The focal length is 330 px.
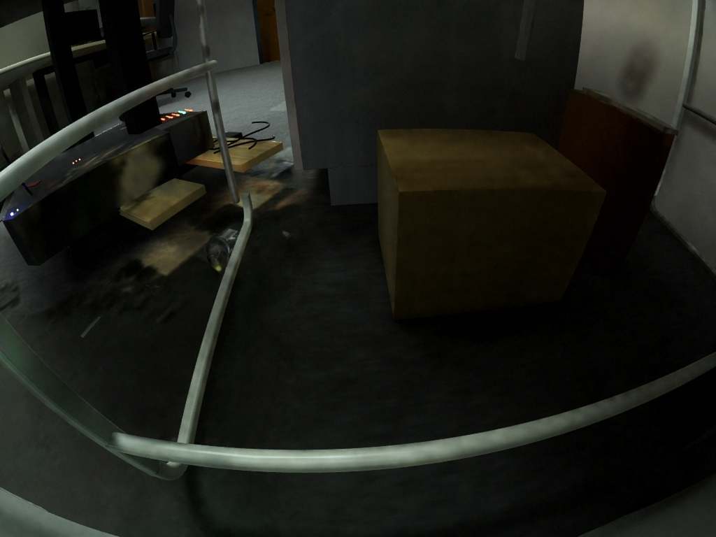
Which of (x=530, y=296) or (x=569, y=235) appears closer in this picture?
(x=569, y=235)

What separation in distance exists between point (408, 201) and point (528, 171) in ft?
0.584

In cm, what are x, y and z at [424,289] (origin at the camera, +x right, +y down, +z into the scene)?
(9.0, 2.9, 44.3)

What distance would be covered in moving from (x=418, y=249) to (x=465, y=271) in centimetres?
8.0

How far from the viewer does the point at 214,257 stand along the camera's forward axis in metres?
0.545

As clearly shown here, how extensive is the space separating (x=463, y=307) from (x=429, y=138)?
0.852 ft

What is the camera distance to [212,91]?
496mm

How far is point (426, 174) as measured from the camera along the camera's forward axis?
372 millimetres

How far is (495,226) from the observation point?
0.379m

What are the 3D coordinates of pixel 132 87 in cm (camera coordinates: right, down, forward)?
(-51.1, -40.9, 55.2)

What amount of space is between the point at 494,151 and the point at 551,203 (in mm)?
122

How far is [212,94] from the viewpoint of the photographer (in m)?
0.499

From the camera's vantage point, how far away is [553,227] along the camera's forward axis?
38.3cm

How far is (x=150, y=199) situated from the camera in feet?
1.853

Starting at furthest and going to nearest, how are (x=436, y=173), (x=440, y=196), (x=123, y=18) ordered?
(x=123, y=18), (x=436, y=173), (x=440, y=196)

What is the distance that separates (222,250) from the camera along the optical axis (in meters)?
0.559

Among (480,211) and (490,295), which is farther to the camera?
(490,295)
